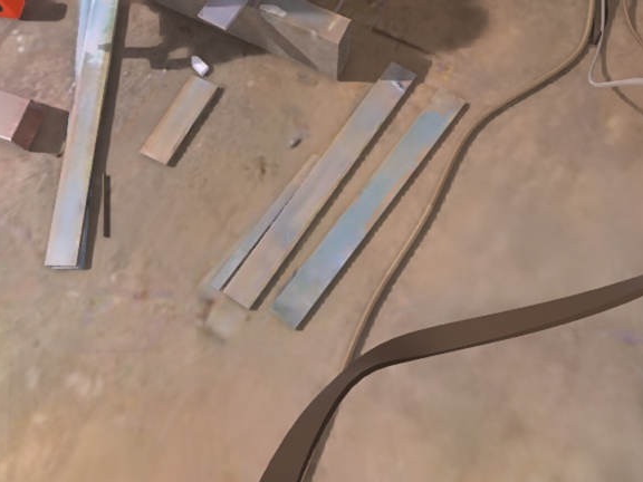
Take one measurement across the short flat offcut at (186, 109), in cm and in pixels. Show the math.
Real size ≈ 16.0 cm
Edges: (153, 159), (206, 80)
Apparent size = √((206 - 153)² + (159 - 80)²) = 95 px
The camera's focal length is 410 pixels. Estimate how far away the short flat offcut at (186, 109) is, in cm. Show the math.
Depth = focal length · real size / apparent size = 410 · 16.0 / 95 = 69.1 cm
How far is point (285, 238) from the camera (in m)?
0.633
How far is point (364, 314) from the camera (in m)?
0.606
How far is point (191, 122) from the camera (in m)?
0.679
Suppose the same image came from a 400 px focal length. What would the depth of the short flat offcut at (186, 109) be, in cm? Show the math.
Depth = focal length · real size / apparent size = 400 · 16.0 / 95 = 67.4 cm
